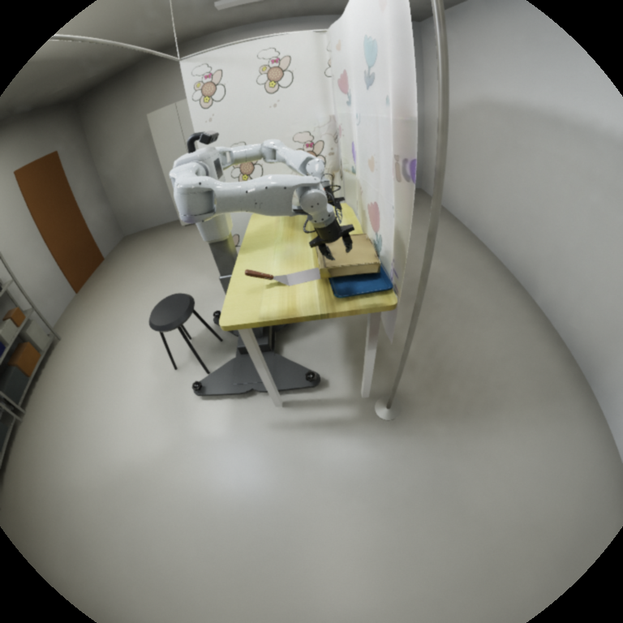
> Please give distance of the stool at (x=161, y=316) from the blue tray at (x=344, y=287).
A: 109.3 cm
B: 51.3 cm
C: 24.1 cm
A
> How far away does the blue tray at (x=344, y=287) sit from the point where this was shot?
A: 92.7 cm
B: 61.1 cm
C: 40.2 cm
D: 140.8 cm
A
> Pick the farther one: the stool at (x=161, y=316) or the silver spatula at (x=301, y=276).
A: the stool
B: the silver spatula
A
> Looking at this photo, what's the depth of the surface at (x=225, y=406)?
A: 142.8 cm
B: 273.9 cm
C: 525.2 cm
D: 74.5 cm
A
